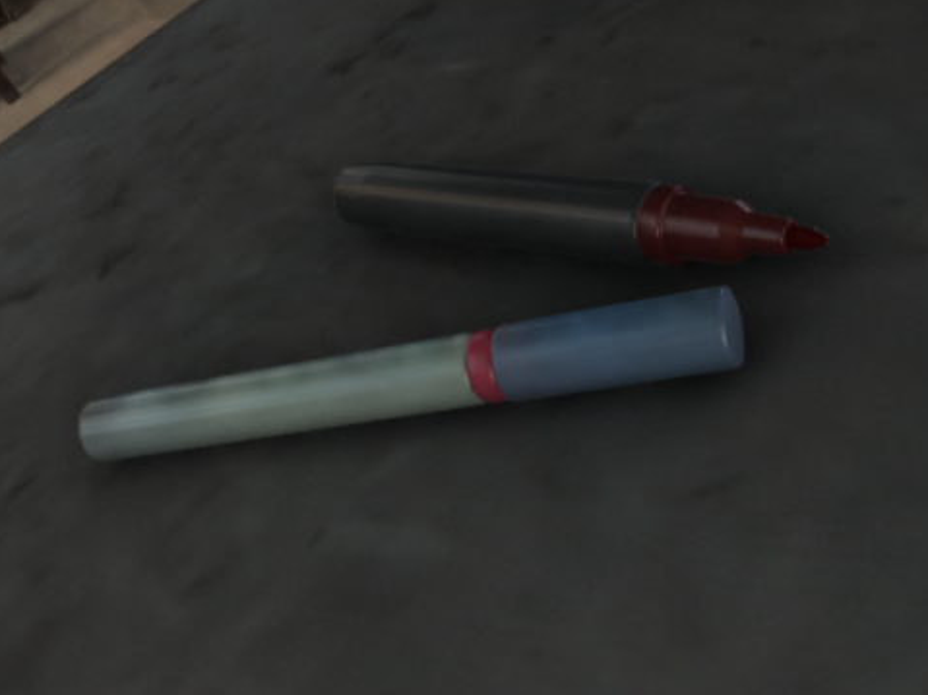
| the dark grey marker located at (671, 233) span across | 1.5 cm |
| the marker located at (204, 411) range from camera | 24.7 cm |
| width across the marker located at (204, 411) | 1.3 cm |
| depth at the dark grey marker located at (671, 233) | 23.2 cm |
